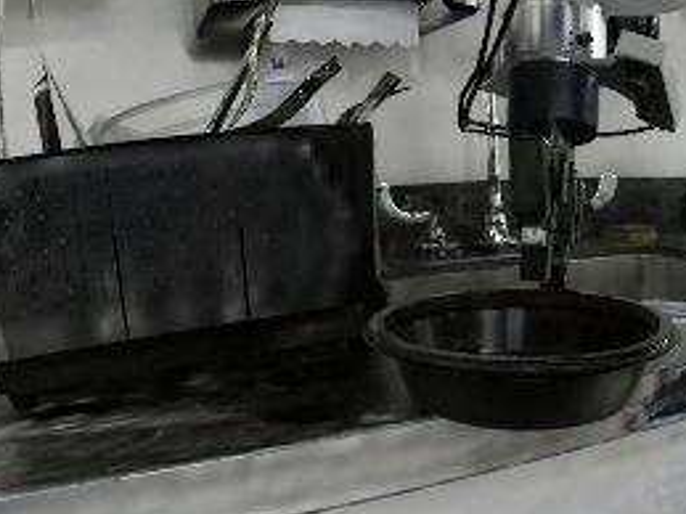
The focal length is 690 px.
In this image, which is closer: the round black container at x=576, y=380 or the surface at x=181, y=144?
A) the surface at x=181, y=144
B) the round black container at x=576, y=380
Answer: B
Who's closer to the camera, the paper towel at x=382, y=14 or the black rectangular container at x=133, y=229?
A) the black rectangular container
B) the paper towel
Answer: A
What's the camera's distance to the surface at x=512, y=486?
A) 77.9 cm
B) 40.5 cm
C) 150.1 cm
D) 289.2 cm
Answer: B
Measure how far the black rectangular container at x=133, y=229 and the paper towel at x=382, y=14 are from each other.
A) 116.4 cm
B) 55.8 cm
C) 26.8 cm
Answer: B
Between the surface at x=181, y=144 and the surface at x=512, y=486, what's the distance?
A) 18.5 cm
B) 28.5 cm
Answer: B
